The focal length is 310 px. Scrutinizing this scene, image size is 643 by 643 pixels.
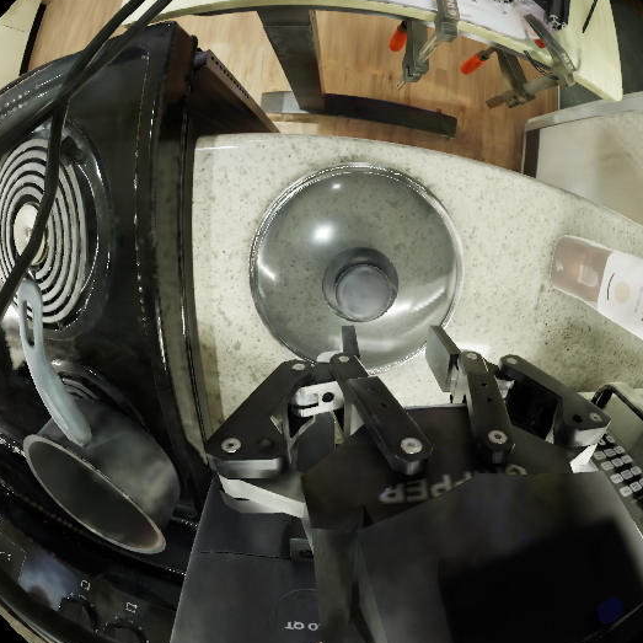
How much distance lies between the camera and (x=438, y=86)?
83.7 centimetres

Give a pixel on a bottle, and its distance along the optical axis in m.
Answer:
(607, 279), 0.170 m

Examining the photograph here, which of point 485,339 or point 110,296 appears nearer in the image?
point 110,296

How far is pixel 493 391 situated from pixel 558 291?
273 mm

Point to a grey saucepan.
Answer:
[127, 461]

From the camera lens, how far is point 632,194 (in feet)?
1.410

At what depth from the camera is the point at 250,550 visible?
20.7 cm

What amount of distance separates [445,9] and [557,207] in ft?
0.752

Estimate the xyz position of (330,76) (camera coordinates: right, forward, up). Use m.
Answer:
(0.026, 0.849, 0.875)

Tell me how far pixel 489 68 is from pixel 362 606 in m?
1.434

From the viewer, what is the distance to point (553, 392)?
0.297 feet

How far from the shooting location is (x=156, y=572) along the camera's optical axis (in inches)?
11.11

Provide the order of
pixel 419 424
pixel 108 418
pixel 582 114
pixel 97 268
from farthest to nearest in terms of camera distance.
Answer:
1. pixel 582 114
2. pixel 108 418
3. pixel 97 268
4. pixel 419 424

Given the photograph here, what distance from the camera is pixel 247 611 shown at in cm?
15.4

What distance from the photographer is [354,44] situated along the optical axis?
0.788 meters

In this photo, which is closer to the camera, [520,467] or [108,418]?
[520,467]

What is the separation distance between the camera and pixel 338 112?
828 millimetres

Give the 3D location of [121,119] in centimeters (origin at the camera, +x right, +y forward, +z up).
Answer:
(-16.2, 17.0, 16.0)

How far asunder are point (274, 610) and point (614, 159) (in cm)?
110.2
